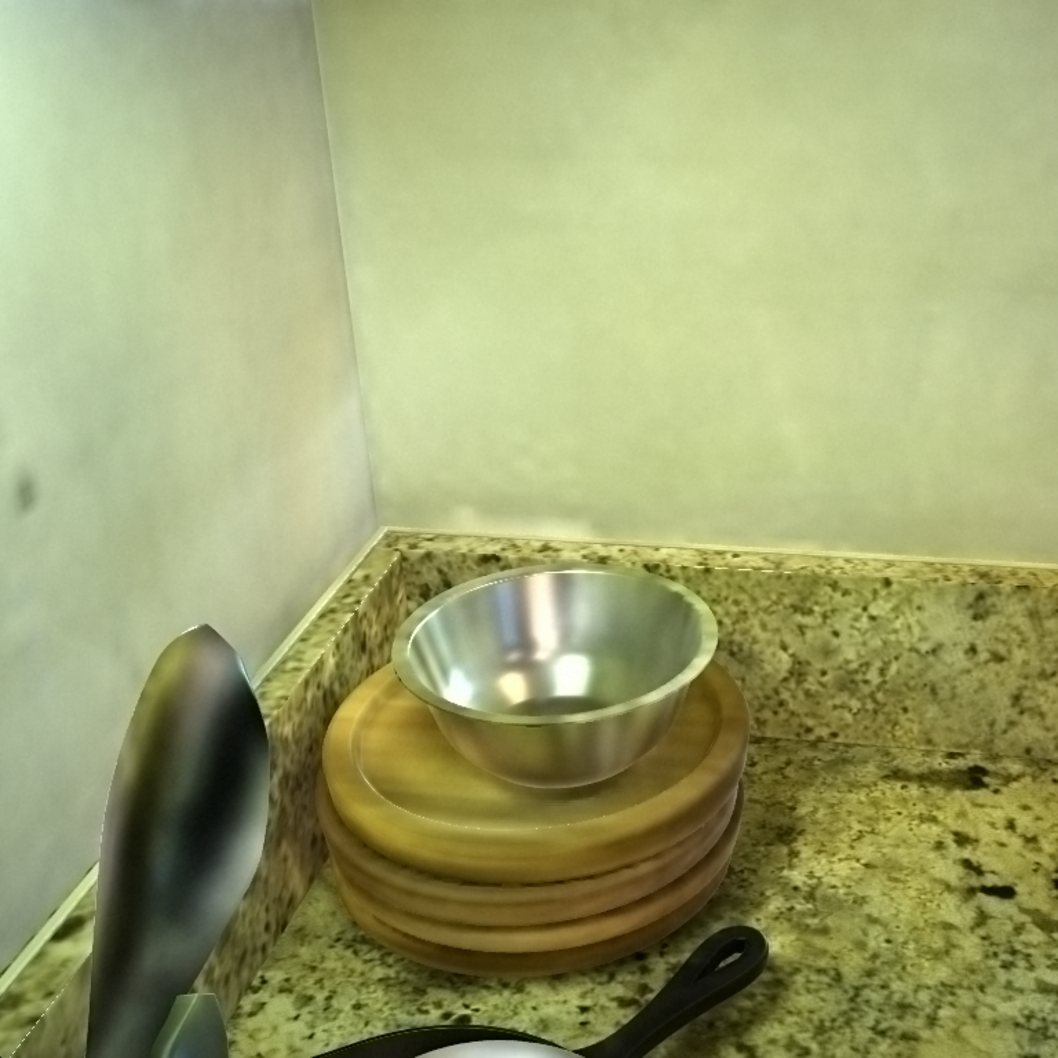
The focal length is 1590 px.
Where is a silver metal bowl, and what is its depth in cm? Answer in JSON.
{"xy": [564, 667], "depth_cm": 74.1}
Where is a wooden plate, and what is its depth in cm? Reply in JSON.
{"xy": [674, 861], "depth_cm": 66.5}
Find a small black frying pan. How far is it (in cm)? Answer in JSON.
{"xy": [670, 1015], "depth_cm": 61.3}
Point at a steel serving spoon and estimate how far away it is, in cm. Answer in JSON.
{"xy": [170, 909], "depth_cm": 36.0}
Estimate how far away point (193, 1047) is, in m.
0.344
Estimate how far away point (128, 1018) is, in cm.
34.6
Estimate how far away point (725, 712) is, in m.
0.718
